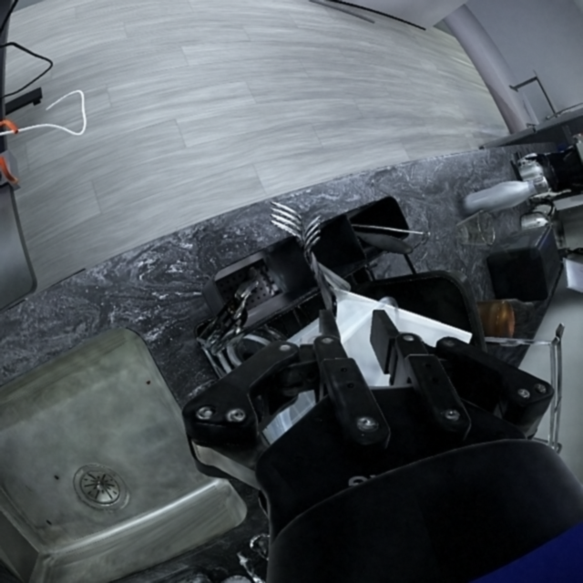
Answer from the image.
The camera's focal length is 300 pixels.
How much farther away does pixel (288, 79) sit than the metal utensil at (332, 301)? I need it in centimetres. Return JSON. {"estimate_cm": 130}
How much farther away does pixel (107, 155) sit than the sink drain strainer at (96, 489)? I need it in centimetres. Return JSON. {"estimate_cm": 64}
How much farther away does pixel (199, 493) sit than pixel (350, 473)? I need it in centimetres. Return JSON. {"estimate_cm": 43}
Distance, pixel (288, 79) to the metal utensil at (332, 301)? I need it in centimetres. Return JSON. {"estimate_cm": 185}
Estimate how far from the lens pixel (180, 470) is. I need it in centimetres. Return JSON. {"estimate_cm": 49}
I'm checking: pixel (184, 240) further than 20 cm from the camera? Return JSON. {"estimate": true}
What's the depth to pixel (194, 115)? I need it in centimetres. Return JSON. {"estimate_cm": 125}
